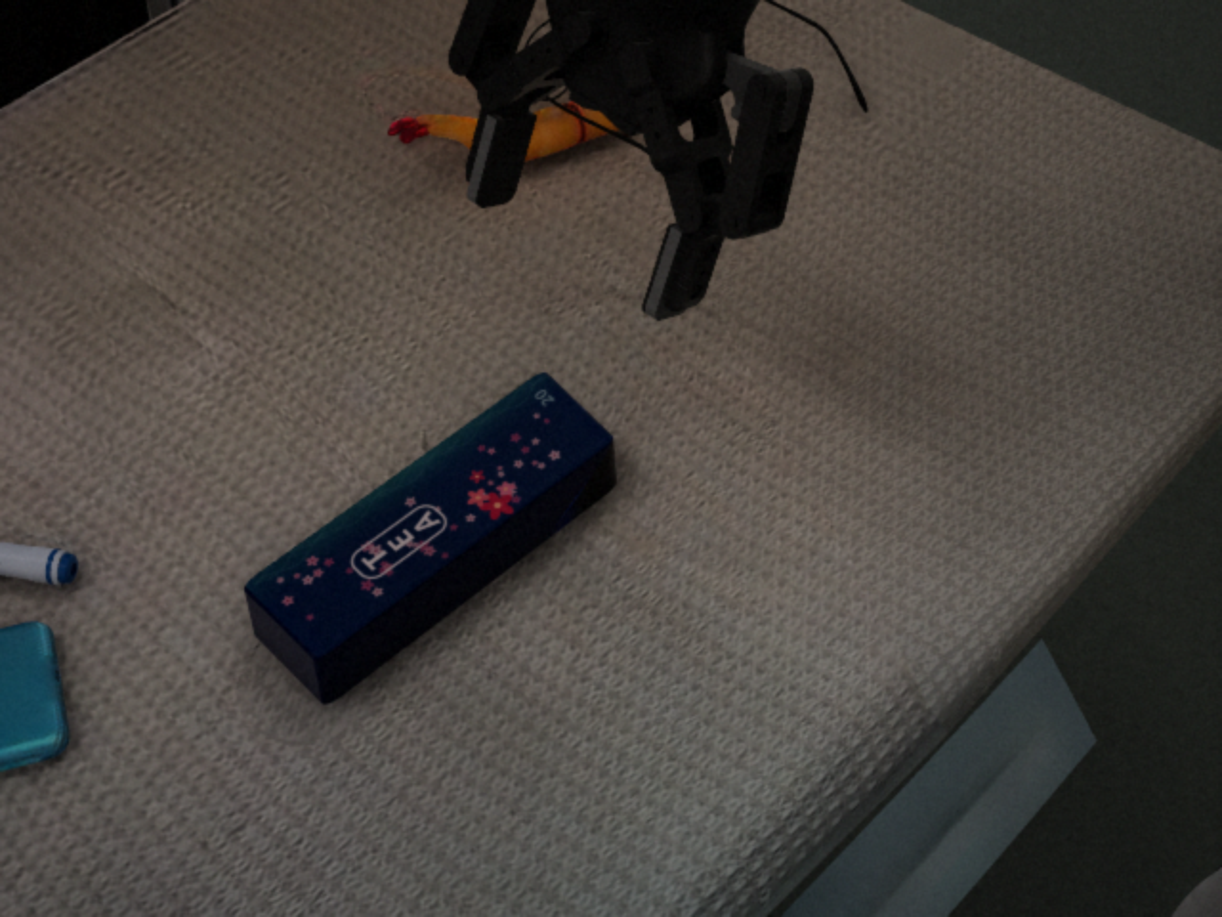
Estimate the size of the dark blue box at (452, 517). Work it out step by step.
Actual size ~ 17.3 cm
Edge pixels: (273, 655), (589, 413)
Size in pixels = sqrt((589 - 273)**2 + (655 - 413)**2) = 398 px
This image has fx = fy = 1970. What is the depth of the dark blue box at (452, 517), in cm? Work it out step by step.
Depth = focal length * actual size / size in pixels = 1970 * 17.3 / 398 = 85.6 cm
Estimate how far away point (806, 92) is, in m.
0.679
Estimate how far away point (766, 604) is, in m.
0.829
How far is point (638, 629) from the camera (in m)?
0.820
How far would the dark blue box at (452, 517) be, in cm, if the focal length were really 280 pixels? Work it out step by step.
Depth = focal length * actual size / size in pixels = 280 * 17.3 / 398 = 12.2 cm
